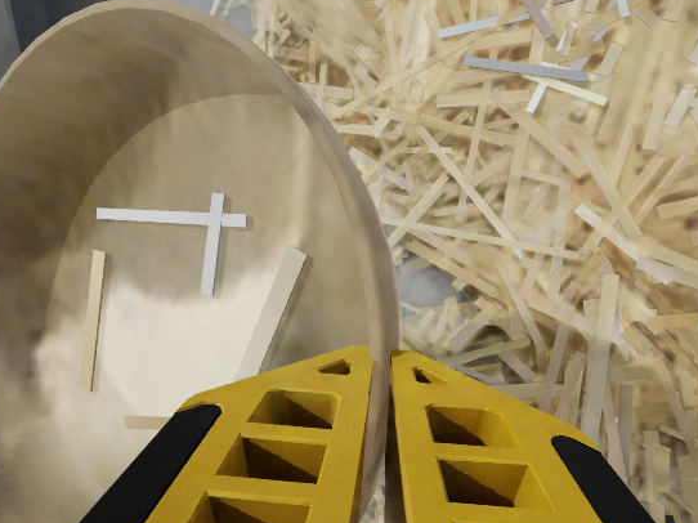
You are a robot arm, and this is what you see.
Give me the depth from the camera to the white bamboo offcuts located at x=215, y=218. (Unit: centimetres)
13.7 cm or so.
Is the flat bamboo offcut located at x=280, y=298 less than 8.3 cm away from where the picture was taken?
no
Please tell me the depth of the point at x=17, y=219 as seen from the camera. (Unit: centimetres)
Around 17.0 cm.
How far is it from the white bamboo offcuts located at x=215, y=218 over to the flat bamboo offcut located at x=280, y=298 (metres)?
Around 0.031 m.
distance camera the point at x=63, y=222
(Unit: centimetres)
17.4 cm from the camera.
